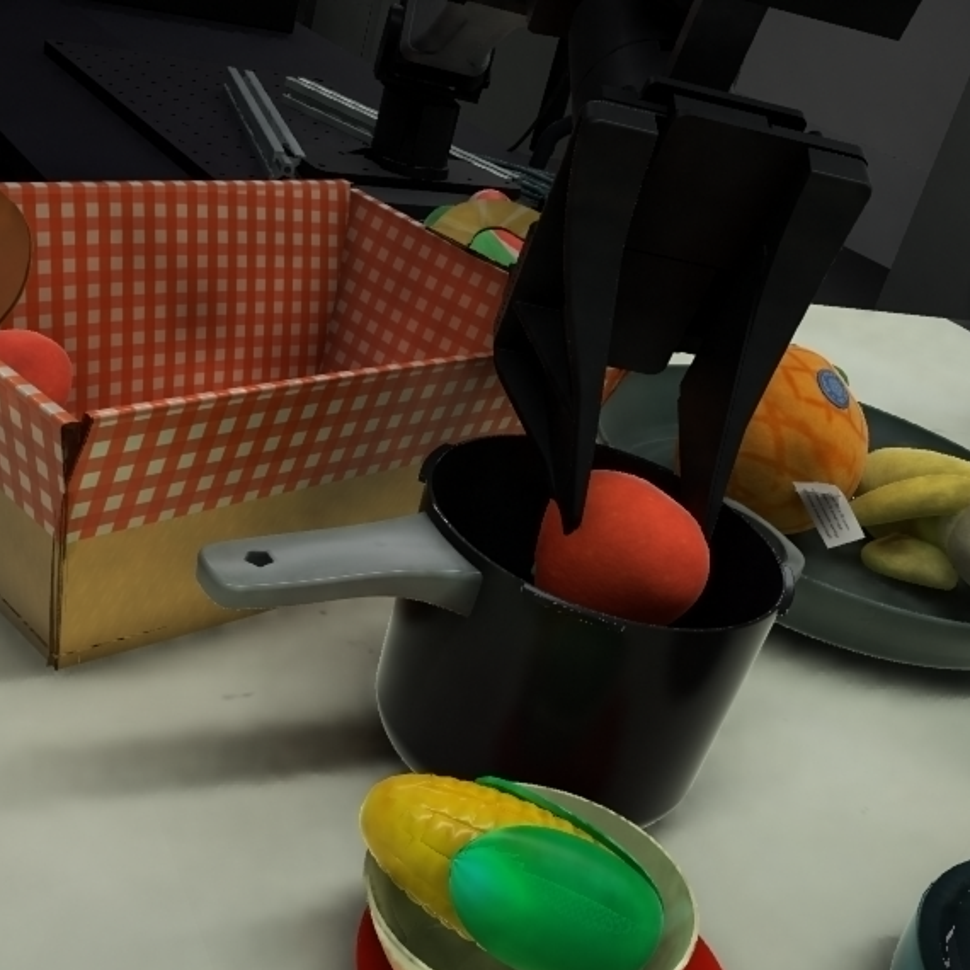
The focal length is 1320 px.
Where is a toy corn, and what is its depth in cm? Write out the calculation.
Location: (496, 865)
Opposite edges: (371, 788), (651, 956)
Span in the image = √((651 − 371)² + (956 − 788)²) = 327 px
Real span ≈ 7.7 cm
Distance from the camera = focal length × real span ÷ span in the image = 1320 × 7.7 ÷ 327 = 31.1 cm
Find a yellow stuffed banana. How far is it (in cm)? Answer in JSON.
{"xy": [918, 504], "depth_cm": 58.6}
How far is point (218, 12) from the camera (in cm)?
160.4
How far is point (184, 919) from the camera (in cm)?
33.2
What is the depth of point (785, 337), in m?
0.394
